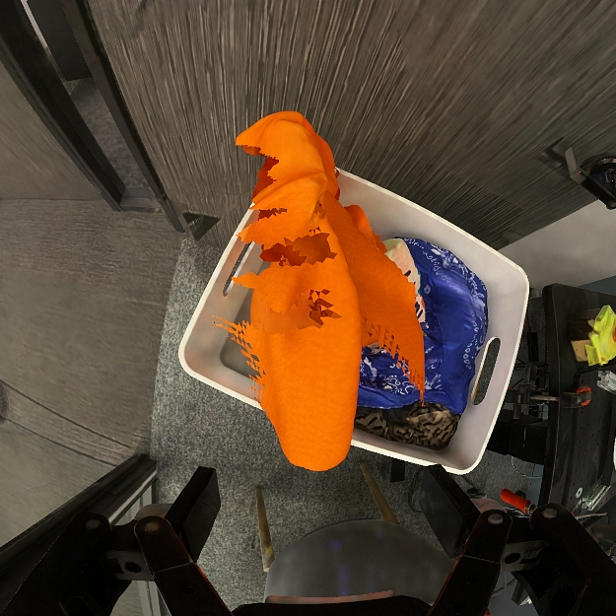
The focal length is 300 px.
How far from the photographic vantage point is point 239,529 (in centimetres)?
96.6

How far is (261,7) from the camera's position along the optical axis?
0.772ft

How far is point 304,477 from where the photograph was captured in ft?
3.432

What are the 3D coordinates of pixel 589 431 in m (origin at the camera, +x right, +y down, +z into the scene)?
(0.473, 0.208, 0.321)

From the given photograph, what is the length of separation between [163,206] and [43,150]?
0.556 meters

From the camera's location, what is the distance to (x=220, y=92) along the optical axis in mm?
391

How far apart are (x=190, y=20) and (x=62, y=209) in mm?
1291

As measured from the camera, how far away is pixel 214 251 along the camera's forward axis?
44.51 inches

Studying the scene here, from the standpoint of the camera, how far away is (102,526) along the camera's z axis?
5.7 cm

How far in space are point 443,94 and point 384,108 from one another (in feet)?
0.310

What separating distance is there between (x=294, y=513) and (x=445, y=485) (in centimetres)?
119.5

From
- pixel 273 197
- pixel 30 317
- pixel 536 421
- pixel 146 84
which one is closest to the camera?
pixel 273 197

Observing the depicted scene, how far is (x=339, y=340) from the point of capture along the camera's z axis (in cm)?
22.1

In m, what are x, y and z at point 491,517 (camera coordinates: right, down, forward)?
(0.054, 0.063, 0.063)

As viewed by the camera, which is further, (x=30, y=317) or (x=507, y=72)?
(x=30, y=317)

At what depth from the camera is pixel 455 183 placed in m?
0.512

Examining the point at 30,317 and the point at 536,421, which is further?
the point at 30,317
